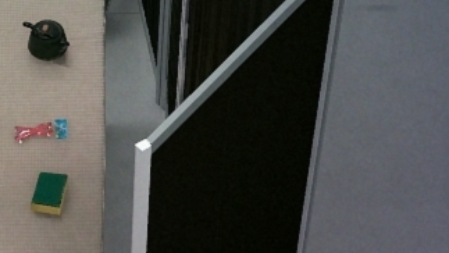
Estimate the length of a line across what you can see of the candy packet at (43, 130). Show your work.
True size: about 12.6 cm
Endpoints: (14, 133), (66, 128)
Size in the image = sqrt((66 - 14)^2 + (133 - 128)^2) = 52 px
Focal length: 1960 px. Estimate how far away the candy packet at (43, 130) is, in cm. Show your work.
Depth = focal length * true size / size in the image = 1960 * 12.6 / 52 = 474.9 cm
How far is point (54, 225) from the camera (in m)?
4.469
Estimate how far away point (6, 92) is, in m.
4.733
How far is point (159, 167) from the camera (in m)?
3.404
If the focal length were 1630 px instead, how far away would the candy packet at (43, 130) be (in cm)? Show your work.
Depth = focal length * true size / size in the image = 1630 * 12.6 / 52 = 395.0 cm
